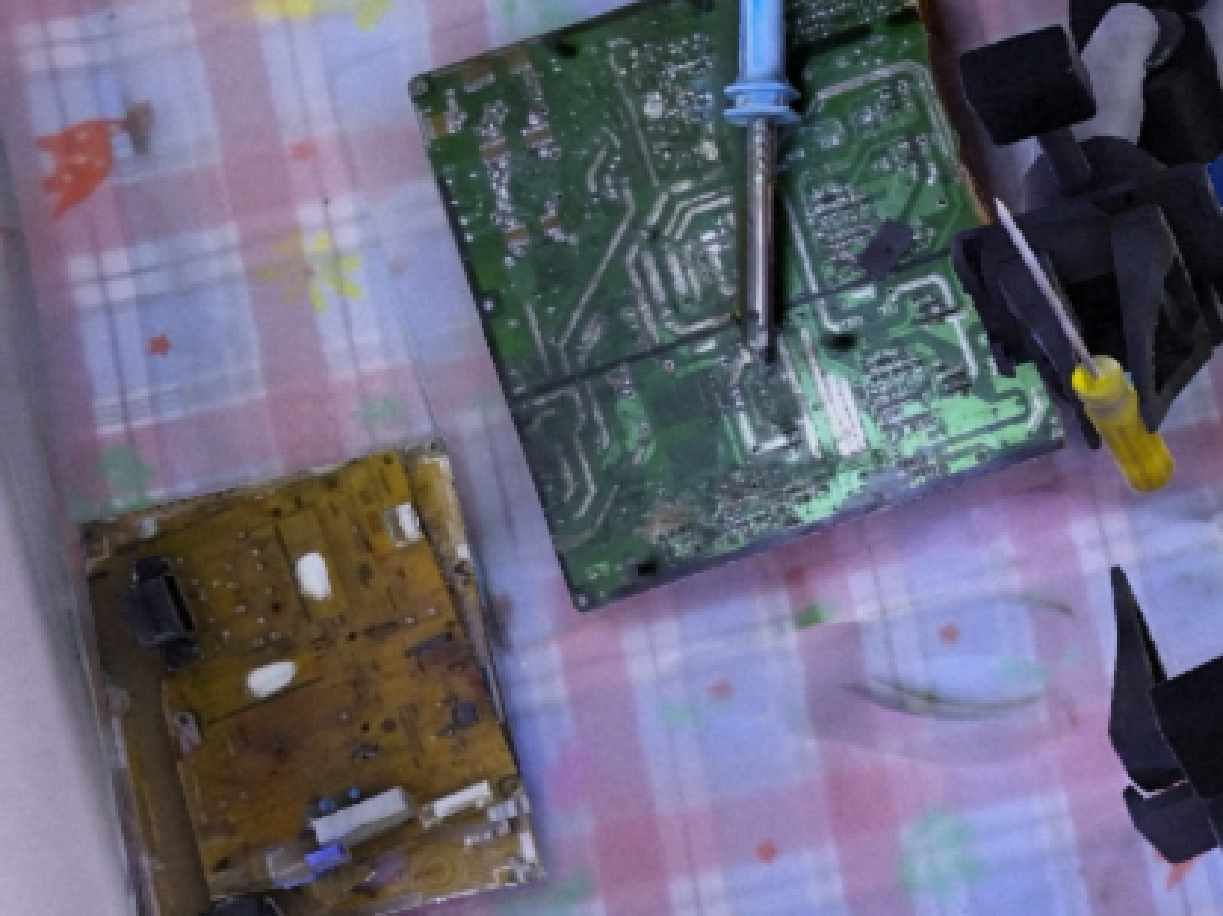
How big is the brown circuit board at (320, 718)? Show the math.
Real size ≈ 16.2 cm
Edges: (241, 505), (370, 853)
Size in pixels = √((370 - 241)² + (853 - 505)²) = 371 px
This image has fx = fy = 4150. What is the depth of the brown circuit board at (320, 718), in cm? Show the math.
Distance = focal length × real size / size in pixels = 4150 × 16.2 / 371 = 181.2 cm
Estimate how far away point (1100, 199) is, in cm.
156.4
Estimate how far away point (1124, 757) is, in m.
1.470
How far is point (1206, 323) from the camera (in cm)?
157.3
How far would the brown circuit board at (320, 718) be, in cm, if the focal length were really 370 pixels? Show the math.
Distance = focal length × real size / size in pixels = 370 × 16.2 / 371 = 16.2 cm
